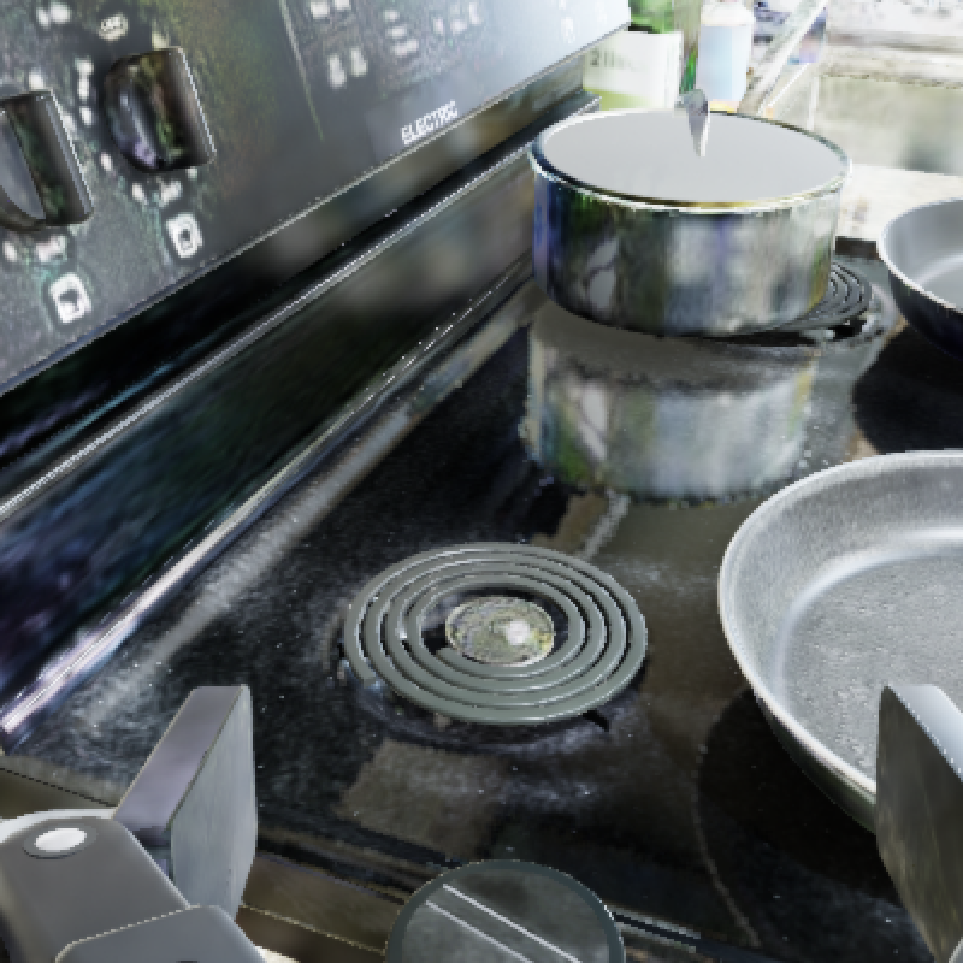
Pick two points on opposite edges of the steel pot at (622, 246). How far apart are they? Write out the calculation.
Real size: about 20.2 cm
Edges: (532, 237), (832, 259)
Size in pixels = sqrt((832 - 532)^2 + (259 - 237)^2) = 301 px
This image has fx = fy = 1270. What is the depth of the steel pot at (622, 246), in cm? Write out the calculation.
Distance = focal length * real size / size in pixels = 1270 * 20.2 / 301 = 85.2 cm
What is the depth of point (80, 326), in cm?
47.2
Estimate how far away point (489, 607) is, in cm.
58.0
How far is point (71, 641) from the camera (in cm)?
53.0
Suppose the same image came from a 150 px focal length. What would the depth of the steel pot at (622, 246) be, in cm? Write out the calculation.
Distance = focal length * real size / size in pixels = 150 * 20.2 / 301 = 10.1 cm
